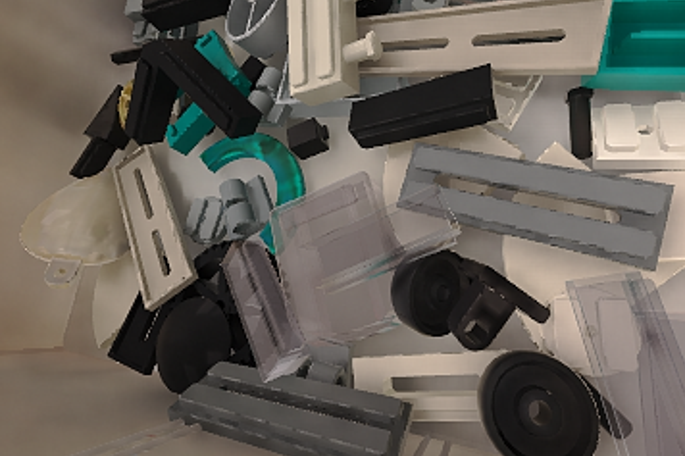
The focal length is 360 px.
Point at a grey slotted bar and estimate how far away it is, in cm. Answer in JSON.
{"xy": [541, 224], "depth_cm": 6.7}
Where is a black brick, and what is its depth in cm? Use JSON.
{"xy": [378, 126], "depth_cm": 8.3}
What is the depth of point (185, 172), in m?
0.128
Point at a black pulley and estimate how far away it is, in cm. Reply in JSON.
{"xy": [578, 430], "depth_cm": 5.9}
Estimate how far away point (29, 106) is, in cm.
12.2
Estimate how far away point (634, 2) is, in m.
0.070
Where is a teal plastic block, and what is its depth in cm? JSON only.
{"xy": [639, 56], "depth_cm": 7.6}
